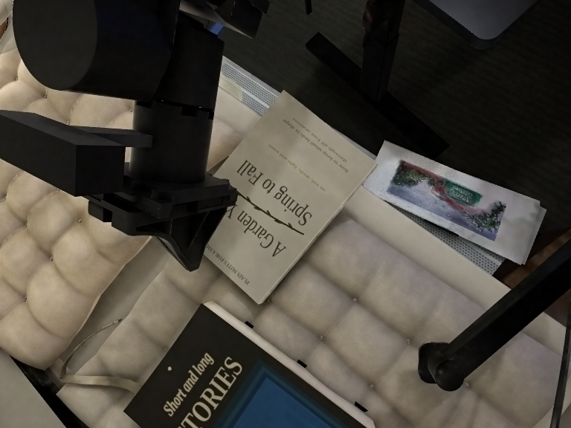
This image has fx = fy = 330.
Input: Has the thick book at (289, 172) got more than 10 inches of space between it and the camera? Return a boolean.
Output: True
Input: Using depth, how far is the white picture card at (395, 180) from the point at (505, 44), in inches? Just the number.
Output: 38.5
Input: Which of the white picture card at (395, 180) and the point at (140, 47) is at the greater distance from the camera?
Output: white picture card at (395, 180)
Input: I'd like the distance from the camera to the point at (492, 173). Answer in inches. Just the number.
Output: 44.2
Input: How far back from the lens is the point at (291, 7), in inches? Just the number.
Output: 54.0
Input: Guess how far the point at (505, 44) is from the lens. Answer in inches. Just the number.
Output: 46.8
